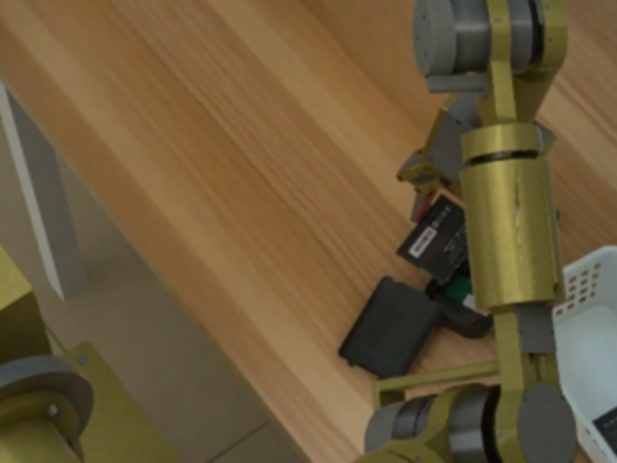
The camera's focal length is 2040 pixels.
**The black battery cover at pixel (x=391, y=340) is how far from the camera? Roughly is fine.**
6 feet.

**What's the camera depth reading for the surface at (x=407, y=50)? Roughly is fine.**
7 feet.

**Which is at a greater distance from the camera, the surface at (x=461, y=56) or the surface at (x=107, y=166)?**
The surface at (x=107, y=166).

**Please tell me the depth of the surface at (x=358, y=33) as seen from the camera. Roughly is fine.**
7 feet.

**how far away is the black battery cover at pixel (x=391, y=340) from the surface at (x=358, y=33)
Roughly is fine.**
1 foot.

**What's the camera depth reading for the surface at (x=306, y=265)? Roughly is fine.**
6 feet.

**For this image, determine the depth of the surface at (x=87, y=215). Roughly is fine.**
9 feet.

